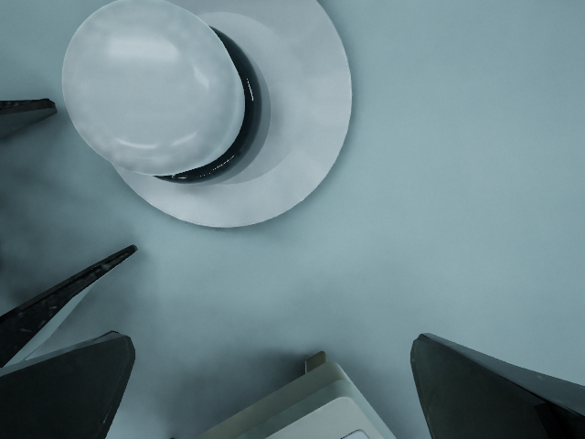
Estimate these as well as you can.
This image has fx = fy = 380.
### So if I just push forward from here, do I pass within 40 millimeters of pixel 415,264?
no

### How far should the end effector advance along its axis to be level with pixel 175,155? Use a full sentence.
The axial distance from the jaws to pixel 175,155 is 36 millimeters.

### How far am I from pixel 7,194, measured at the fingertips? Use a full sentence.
The straight-line distance between the gripper tips and pixel 7,194 is 188 millimeters.

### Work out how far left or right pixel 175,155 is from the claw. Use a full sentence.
Relative to the jaws, the side-to-side position of pixel 175,155 is 30 millimeters left.

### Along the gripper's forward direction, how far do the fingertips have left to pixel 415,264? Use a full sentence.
Depth-wise, along the approach, pixel 415,264 lies in front of the fingers by 91 millimeters.

